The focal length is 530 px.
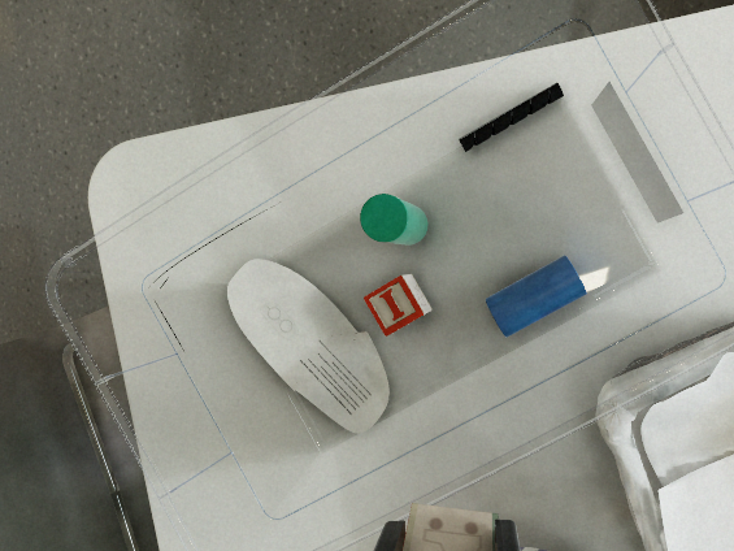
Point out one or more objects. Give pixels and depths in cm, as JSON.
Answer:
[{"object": "green cylinder", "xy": [385, 220], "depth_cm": 31.1}, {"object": "toy block", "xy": [399, 299], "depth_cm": 34.2}]

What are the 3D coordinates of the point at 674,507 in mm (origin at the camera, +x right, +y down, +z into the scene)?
(161, 120, 241)

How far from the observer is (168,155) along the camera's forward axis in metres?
0.42

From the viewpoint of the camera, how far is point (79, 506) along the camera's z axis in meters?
0.83

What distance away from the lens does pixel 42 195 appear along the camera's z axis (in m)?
1.37

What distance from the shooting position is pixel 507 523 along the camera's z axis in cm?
15.9

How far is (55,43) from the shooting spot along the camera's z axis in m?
1.35

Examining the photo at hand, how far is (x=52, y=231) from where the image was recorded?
136.9 centimetres

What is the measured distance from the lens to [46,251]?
4.514ft

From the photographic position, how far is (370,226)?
314 mm
